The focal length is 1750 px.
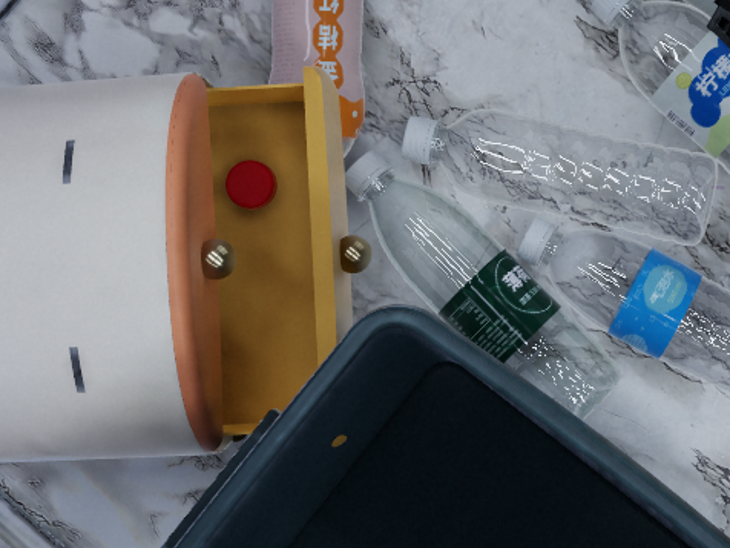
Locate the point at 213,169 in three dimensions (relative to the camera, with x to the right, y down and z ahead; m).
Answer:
(-0.094, -0.066, 1.122)

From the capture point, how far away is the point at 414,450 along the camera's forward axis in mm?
1201

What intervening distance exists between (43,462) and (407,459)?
0.812ft

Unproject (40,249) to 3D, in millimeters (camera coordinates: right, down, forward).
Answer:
(-173, -14, 975)

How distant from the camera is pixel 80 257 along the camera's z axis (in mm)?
972

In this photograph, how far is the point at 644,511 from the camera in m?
1.181

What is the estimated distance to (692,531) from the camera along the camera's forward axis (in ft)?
2.763

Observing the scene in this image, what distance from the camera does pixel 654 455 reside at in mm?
1187

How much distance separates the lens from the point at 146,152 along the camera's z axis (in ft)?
3.216

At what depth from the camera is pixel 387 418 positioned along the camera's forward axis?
46.72 inches

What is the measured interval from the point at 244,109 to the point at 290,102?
0.029 m

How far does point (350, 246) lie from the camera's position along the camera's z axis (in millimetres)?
1064

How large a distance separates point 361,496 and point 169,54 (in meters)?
0.331

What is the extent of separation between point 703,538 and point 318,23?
47.0 centimetres
